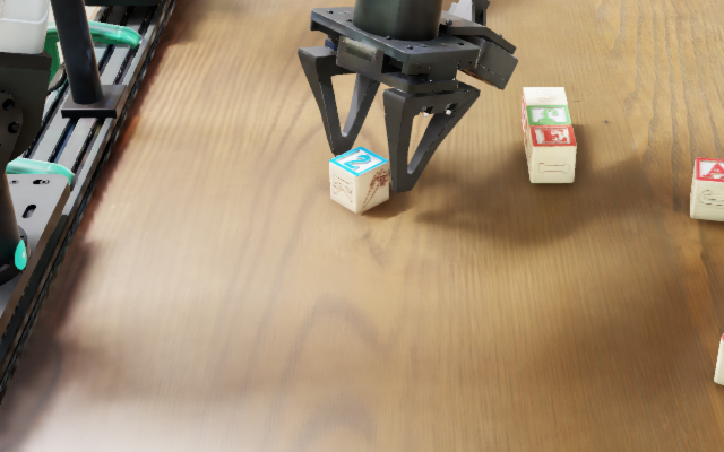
How wide is the letter block seen at (560, 150), so I know how far to open the claw?

32 millimetres

Guess how far the block seen at (543, 116) is from the lens.

857 millimetres

